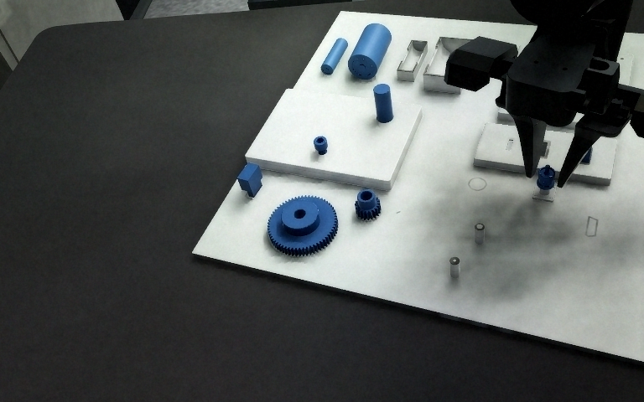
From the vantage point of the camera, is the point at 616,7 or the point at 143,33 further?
the point at 143,33

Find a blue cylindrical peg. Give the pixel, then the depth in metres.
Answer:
(382, 99), 0.623 metres

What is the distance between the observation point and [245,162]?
26.38 inches

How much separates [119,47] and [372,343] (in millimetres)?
553

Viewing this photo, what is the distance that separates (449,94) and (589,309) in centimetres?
27.5

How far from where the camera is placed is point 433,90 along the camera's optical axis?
683mm

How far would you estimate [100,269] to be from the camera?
60.7 centimetres

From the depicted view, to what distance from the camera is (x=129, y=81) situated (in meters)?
0.799

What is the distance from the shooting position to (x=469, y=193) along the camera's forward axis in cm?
58.5

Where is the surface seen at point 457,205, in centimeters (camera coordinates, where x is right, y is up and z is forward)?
(11.9, -0.4, 57.8)

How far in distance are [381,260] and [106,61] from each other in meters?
0.488

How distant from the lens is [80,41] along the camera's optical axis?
34.66 inches

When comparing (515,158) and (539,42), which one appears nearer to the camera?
(539,42)

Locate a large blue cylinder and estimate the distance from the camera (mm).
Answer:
[375,42], 705 mm

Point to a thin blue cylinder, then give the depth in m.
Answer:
(342,45), 0.742 m

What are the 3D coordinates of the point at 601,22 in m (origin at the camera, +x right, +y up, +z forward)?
(0.191, 0.122, 0.451)

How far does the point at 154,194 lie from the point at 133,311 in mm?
137

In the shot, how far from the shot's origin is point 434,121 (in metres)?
0.654

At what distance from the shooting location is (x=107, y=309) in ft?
1.885

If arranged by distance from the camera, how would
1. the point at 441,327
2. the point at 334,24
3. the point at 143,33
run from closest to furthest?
the point at 441,327, the point at 334,24, the point at 143,33
